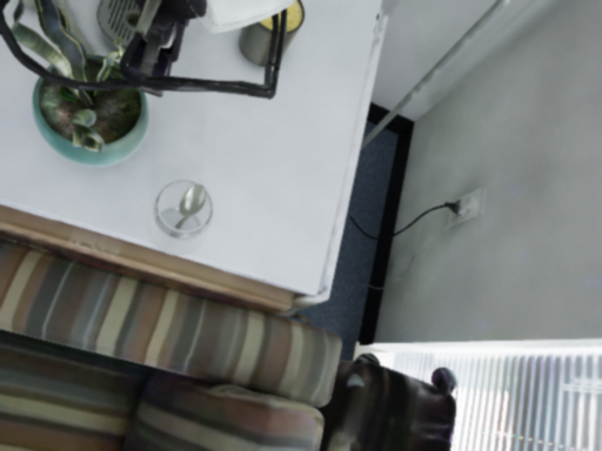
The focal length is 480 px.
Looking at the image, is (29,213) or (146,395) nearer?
(29,213)

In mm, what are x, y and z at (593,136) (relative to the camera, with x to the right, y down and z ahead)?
(512, -156, 849)

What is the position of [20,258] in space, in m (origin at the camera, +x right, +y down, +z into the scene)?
(-0.397, 0.047, 0.685)

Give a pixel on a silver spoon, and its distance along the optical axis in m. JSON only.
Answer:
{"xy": [192, 199], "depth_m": 0.588}

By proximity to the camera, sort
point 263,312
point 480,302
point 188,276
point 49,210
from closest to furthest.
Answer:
point 49,210 → point 188,276 → point 263,312 → point 480,302

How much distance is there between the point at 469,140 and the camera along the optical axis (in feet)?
4.090

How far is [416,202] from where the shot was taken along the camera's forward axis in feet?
4.655

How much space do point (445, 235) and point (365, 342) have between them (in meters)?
0.426

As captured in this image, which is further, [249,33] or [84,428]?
[84,428]

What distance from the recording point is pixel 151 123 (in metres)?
0.739

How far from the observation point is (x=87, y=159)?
61.6 centimetres

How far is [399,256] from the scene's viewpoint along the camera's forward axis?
1414 mm

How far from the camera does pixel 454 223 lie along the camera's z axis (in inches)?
46.40

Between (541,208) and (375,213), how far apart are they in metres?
0.727

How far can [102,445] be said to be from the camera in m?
0.820

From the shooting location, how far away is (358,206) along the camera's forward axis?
159.7 cm

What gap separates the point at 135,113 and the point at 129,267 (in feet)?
0.798

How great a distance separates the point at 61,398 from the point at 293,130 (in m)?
0.596
